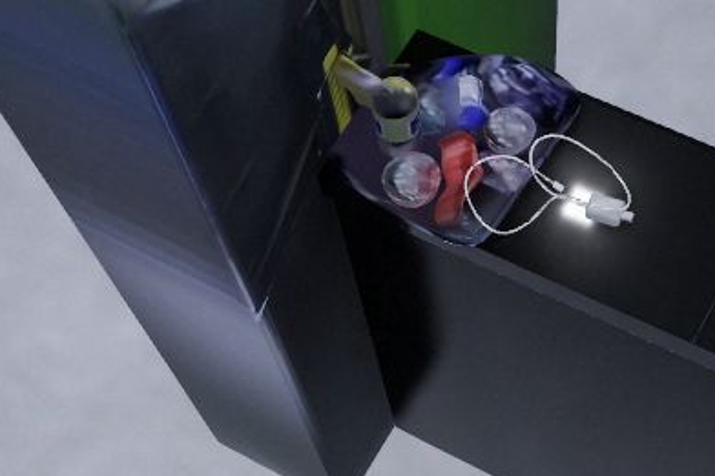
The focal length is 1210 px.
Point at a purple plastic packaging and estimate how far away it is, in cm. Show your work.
Pixel: (538, 86)
Opposite edges: (489, 67), (564, 111)
Apparent span = sqrt((564 - 489)**2 + (111 - 67)**2) = 87 px
Actual span ~ 14.1 cm
Depth = focal length * actual span / apparent span = 1210 * 14.1 / 87 = 196.1 cm
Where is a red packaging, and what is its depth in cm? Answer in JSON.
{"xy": [455, 148], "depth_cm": 188.2}
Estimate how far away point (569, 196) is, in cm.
182.1
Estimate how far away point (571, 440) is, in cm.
243.7
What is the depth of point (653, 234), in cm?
185.5
